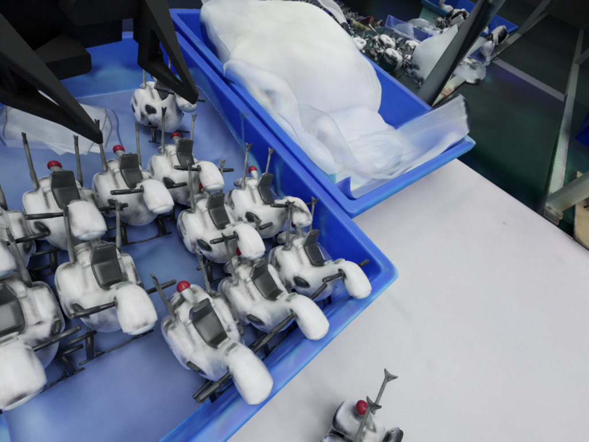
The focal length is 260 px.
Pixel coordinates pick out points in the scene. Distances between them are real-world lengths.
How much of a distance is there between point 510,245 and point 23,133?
2.389 feet

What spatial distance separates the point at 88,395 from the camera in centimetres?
23.0

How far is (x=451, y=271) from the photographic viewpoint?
42.4 centimetres

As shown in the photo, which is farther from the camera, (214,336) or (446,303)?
(446,303)

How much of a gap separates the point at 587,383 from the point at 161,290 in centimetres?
58.0

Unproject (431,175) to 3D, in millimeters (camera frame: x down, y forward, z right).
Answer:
(-100, 563, 299)

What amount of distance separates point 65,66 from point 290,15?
369 mm

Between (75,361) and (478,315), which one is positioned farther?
(478,315)

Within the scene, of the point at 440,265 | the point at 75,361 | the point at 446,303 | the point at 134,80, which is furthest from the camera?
the point at 134,80

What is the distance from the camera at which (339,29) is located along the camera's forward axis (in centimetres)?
46.5

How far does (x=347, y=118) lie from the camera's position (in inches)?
18.57

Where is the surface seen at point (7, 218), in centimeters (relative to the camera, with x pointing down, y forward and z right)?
(-0.3, 25.0, -27.9)

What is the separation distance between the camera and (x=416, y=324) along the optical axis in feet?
1.166

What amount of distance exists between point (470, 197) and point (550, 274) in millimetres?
194

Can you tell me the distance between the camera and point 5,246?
0.204 m

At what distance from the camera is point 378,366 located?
0.311 m

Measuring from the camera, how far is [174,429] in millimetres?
234
